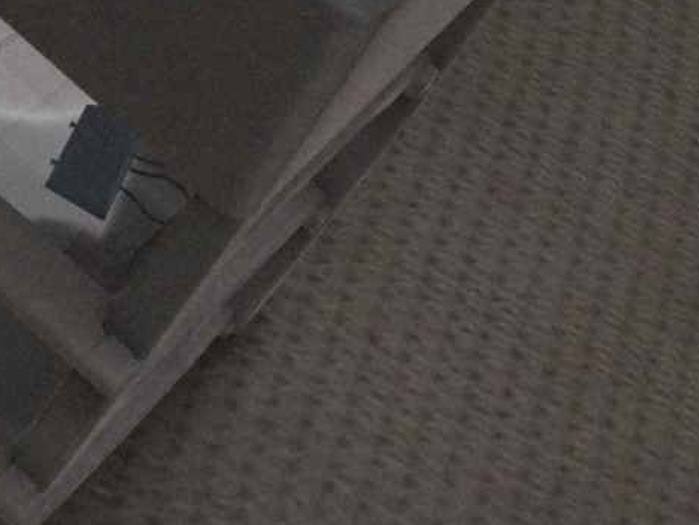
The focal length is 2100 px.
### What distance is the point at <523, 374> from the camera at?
Approximately 0.653m

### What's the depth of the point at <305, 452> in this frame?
Approximately 0.600m

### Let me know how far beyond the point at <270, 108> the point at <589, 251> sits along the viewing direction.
Approximately 0.332m

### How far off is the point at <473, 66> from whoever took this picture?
Approximately 0.717m

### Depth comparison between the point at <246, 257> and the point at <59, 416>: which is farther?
The point at <246, 257>

